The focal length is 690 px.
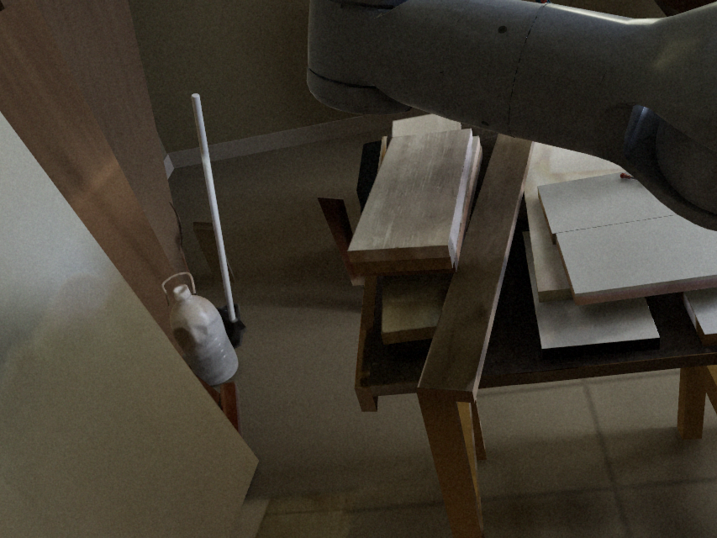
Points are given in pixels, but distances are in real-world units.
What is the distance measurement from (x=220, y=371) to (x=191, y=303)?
0.836ft

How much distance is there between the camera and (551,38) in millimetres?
442

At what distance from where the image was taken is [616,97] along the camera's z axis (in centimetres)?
42.6

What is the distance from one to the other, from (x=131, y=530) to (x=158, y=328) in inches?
18.00

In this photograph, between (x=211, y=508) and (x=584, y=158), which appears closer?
(x=584, y=158)

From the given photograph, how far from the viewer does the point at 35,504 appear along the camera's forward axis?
1257 mm

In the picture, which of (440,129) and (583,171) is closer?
(583,171)

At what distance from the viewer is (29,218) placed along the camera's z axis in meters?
1.37

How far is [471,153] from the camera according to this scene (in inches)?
41.68

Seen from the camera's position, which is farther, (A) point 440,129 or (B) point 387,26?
(A) point 440,129

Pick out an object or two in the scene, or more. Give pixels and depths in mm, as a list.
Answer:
- plastic bottle (195, 339): 2107 mm
- wooden board (392, 226): 877 mm
- long wooden strip (504, 195): 983 mm
- brown edged white panel (630, 206): 893 mm

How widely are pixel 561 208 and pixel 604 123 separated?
1.625 ft

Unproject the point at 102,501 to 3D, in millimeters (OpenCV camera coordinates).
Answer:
(-522, 473, 1399)

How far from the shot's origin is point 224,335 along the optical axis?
7.188ft

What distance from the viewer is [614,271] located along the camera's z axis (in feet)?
2.62

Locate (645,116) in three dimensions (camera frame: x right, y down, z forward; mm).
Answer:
(203, -108, 489)

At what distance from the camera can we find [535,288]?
0.86 metres

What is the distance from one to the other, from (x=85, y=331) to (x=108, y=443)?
240 mm
